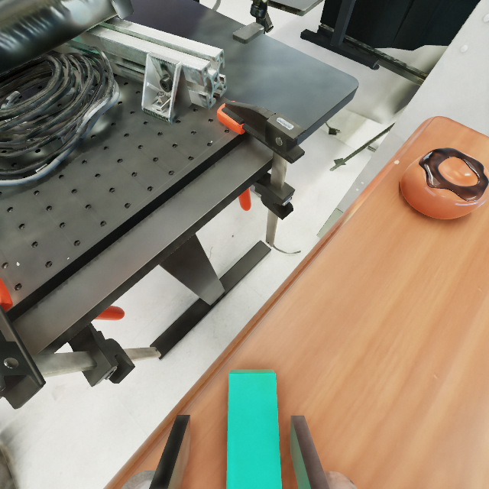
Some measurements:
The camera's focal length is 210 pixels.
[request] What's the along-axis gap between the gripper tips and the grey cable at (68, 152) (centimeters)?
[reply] 10.0 centimetres from the fingertips.
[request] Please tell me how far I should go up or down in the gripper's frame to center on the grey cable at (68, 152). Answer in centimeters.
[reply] Go 18.8 centimetres up.
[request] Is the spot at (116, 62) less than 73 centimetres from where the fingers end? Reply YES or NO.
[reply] YES.
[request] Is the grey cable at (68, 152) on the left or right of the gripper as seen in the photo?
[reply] For the grey cable at (68, 152), it's left.
